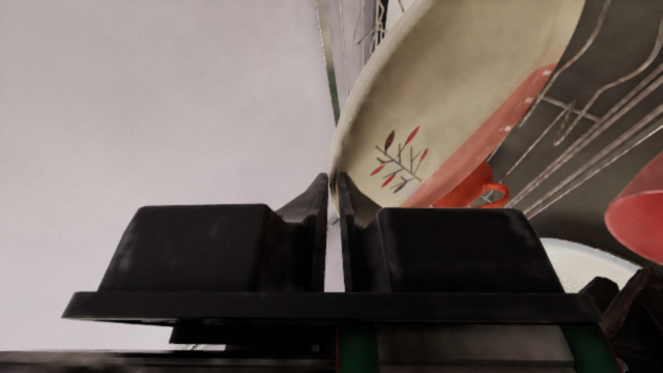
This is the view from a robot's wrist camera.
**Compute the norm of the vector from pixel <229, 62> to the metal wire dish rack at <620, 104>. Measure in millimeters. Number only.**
375

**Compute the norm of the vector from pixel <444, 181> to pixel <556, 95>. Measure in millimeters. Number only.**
150

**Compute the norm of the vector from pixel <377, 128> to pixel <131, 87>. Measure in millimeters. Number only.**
247

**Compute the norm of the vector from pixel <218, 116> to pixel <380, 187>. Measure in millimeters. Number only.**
241

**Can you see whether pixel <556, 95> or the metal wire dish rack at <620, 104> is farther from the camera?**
pixel <556, 95>

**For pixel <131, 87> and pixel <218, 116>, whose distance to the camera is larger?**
pixel <218, 116>

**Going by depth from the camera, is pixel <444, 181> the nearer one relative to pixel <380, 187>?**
no

